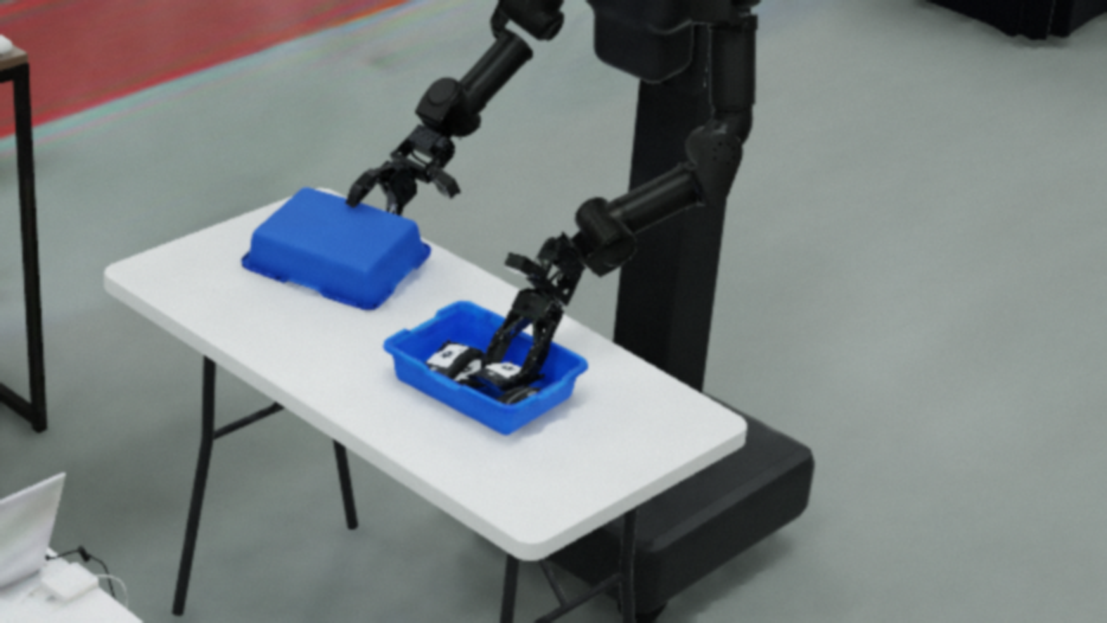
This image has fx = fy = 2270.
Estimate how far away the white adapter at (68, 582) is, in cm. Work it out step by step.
Actual span: about 7.4 cm
Opposite edges: (48, 593), (89, 572)
Span in pixels = sqrt((89 - 48)^2 + (593 - 572)^2) = 46 px
Depth = focal length * actual span / span in pixels = 2270 * 7.4 / 46 = 365.2 cm
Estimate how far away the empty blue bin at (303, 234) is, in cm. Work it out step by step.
Actual span: about 30.7 cm
Opposite edges: (262, 222), (409, 273)
Span in pixels = sqrt((409 - 262)^2 + (273 - 222)^2) = 156 px
Depth = focal length * actual span / span in pixels = 2270 * 30.7 / 156 = 446.7 cm
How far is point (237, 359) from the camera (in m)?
4.207
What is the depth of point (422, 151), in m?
4.631
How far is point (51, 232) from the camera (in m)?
6.128
